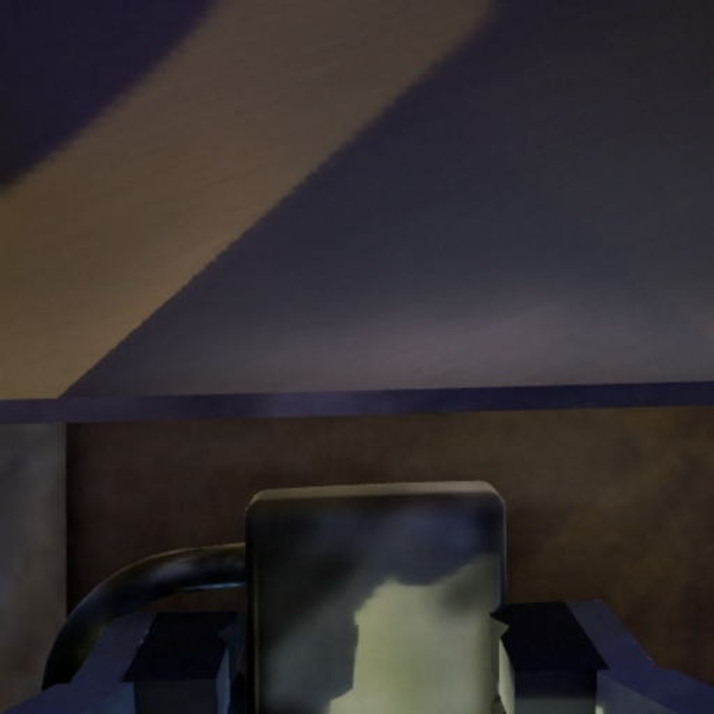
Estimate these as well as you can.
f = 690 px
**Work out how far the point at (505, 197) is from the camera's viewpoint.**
It's about 136 millimeters away.

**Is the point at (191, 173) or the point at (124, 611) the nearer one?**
The point at (124, 611) sits closer.

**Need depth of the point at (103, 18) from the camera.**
137 millimeters or so.

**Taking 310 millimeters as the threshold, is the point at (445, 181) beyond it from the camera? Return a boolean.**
false

